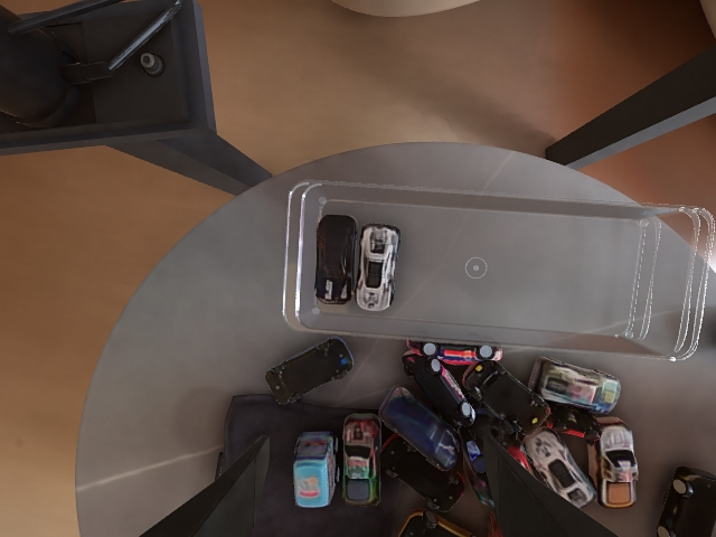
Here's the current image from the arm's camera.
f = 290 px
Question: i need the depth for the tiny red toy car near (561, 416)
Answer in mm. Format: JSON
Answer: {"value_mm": 211}

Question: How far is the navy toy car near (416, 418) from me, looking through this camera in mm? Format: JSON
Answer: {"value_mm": 207}

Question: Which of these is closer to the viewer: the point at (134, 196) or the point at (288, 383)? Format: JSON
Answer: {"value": "point at (288, 383)"}

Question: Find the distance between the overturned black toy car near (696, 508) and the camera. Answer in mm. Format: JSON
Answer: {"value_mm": 203}

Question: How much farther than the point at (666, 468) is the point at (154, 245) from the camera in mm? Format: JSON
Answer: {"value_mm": 431}

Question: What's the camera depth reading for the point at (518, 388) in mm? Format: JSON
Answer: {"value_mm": 207}

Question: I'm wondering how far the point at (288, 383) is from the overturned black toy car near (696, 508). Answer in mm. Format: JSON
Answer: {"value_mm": 321}

